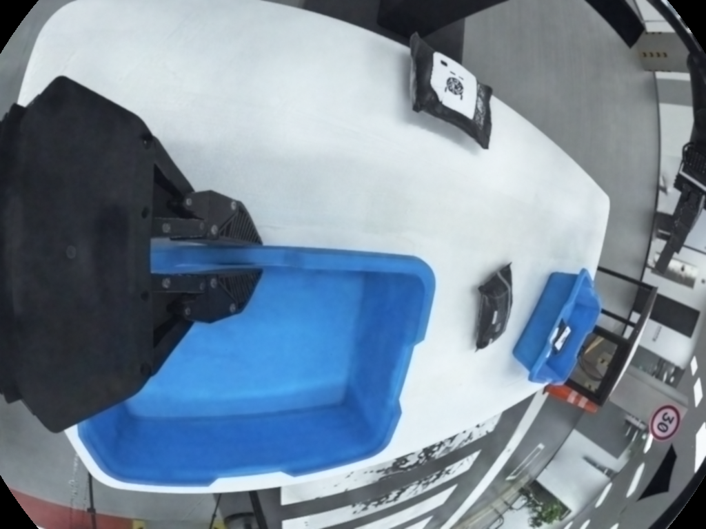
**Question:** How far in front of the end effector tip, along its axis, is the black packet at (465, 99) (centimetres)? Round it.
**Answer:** 7 cm

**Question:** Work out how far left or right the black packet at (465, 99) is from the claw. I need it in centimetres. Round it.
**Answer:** 18 cm right

